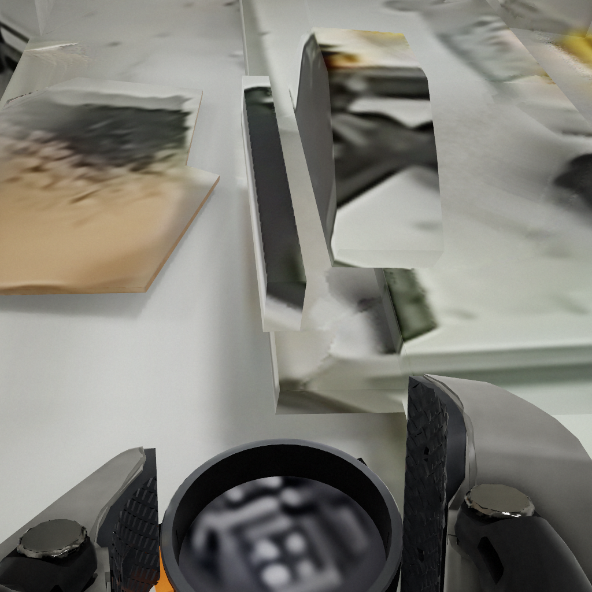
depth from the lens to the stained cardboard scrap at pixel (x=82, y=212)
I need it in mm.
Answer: 269 millimeters
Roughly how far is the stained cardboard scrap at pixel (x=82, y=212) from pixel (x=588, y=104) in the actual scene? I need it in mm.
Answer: 341 millimeters
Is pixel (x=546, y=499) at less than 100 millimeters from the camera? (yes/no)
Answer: Yes
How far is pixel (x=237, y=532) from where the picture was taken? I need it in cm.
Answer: 13.1 centimeters
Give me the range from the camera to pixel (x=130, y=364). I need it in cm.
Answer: 22.7 centimeters
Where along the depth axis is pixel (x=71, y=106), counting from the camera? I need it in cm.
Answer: 33.5 centimeters
